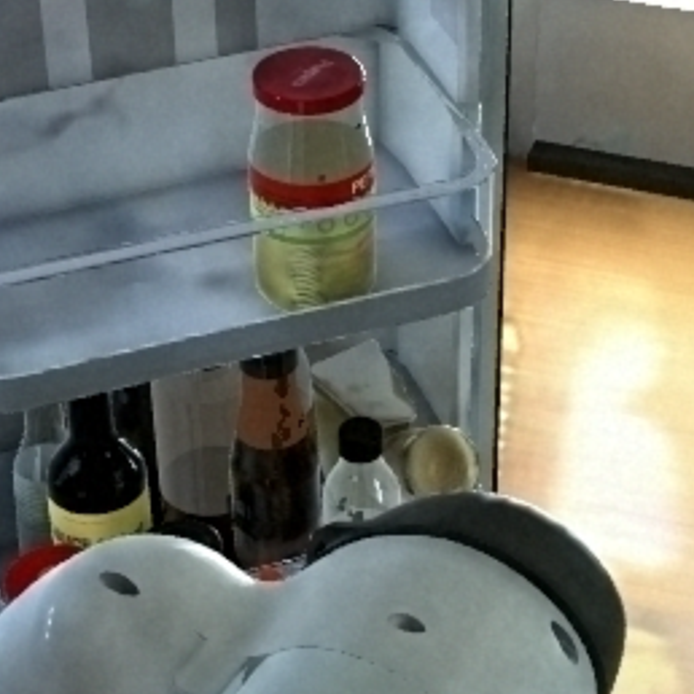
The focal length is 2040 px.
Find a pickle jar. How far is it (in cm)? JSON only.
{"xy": [305, 151], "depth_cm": 118.6}
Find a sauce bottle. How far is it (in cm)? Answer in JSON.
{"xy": [281, 477], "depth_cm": 131.4}
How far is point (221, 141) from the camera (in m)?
1.377
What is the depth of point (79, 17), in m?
1.283
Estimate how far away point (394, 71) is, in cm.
138.6
